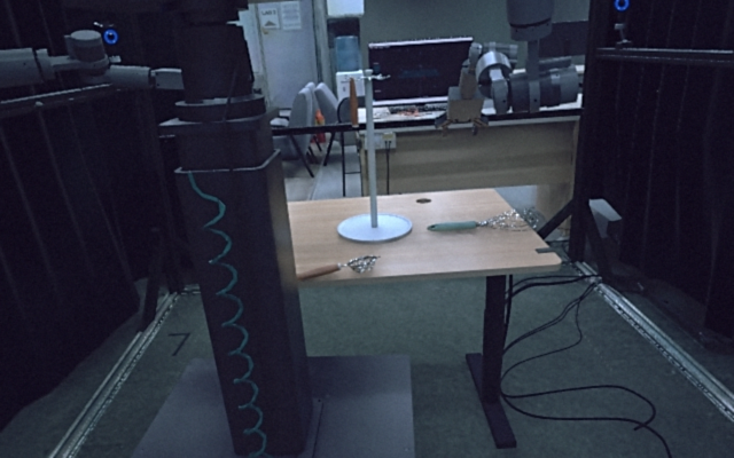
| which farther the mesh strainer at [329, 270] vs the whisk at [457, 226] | The whisk |
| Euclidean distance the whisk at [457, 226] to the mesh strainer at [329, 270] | 0.40 meters |
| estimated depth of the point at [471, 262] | 1.12 meters |
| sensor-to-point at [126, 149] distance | 2.24 meters |
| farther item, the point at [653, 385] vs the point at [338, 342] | The point at [338, 342] |
